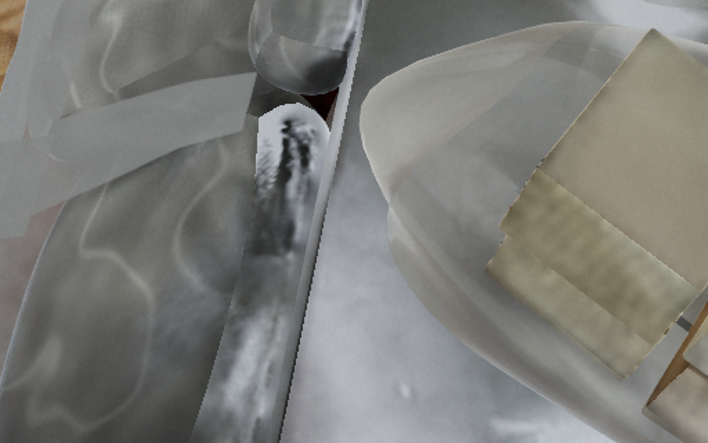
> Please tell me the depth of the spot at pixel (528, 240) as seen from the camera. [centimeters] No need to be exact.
68 centimeters
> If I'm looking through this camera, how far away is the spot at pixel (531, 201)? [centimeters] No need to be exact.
66 centimeters
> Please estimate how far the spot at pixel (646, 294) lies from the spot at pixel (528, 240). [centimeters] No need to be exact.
5 centimeters
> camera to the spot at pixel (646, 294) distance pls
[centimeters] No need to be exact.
66 centimeters
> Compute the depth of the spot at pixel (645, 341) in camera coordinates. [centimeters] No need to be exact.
69 centimeters
